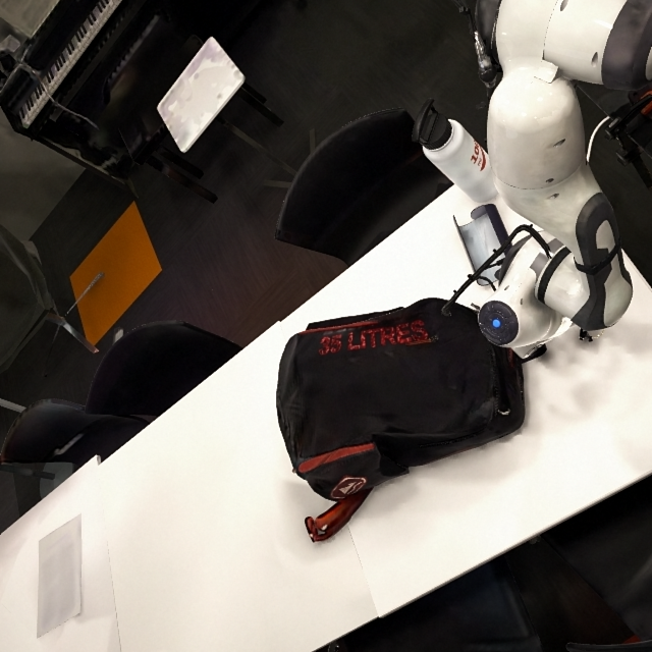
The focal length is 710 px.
What's the camera's distance to the white water bottle at (456, 151)? approximately 141 centimeters
Of the paper sheet at (65, 551) and point (400, 424), which is a longer way from the camera? the paper sheet at (65, 551)
Where along the depth axis is point (560, 118), counting from the camera? approximately 76 centimeters
depth of point (414, 474) approximately 146 centimeters
